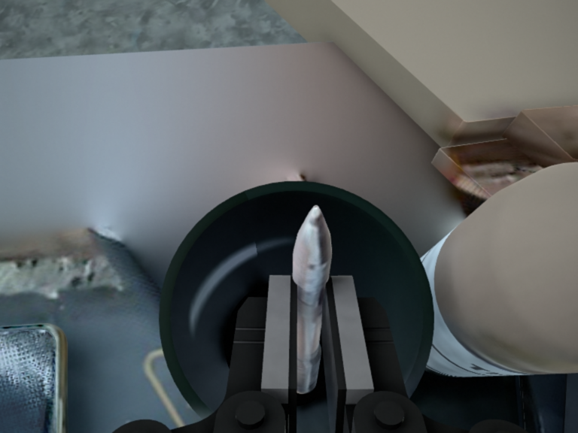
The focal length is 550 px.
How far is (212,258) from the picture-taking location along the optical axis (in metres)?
0.204

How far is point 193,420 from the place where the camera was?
274mm

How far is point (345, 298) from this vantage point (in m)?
0.123

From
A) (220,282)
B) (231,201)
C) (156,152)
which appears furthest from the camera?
(156,152)

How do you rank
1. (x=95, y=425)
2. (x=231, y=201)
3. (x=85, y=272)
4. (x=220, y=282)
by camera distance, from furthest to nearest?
(x=85, y=272) > (x=95, y=425) > (x=220, y=282) > (x=231, y=201)

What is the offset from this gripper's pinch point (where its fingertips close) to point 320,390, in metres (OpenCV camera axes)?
(0.011, 0.062, 0.146)

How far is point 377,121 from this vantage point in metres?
0.328

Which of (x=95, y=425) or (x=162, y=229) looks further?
(x=162, y=229)

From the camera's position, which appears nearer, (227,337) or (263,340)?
(263,340)

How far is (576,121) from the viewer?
0.281 metres

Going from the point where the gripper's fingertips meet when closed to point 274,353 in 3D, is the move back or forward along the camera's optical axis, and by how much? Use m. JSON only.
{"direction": "back", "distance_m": 0.023}

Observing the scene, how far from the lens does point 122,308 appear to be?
290 millimetres

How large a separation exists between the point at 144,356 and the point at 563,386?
211mm

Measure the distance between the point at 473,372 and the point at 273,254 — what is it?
98 millimetres

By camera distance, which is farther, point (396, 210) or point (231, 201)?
point (396, 210)

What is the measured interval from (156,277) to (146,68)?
5.11 inches

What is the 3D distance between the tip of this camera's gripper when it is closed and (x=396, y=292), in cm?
7.5

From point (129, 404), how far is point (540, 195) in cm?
22.0

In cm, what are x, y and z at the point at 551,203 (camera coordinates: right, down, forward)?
(6.8, -0.3, 14.2)

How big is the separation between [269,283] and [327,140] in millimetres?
207

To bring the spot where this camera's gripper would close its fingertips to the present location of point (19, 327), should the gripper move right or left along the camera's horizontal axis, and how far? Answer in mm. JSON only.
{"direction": "left", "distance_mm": 134}

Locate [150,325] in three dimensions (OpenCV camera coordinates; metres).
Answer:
(-0.073, 0.057, 0.288)

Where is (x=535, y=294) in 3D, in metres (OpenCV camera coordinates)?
(0.065, 0.020, 0.144)

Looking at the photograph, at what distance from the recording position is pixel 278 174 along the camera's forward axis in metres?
0.316

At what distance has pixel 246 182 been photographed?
314mm

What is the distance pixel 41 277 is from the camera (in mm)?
294

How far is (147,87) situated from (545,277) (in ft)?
0.852
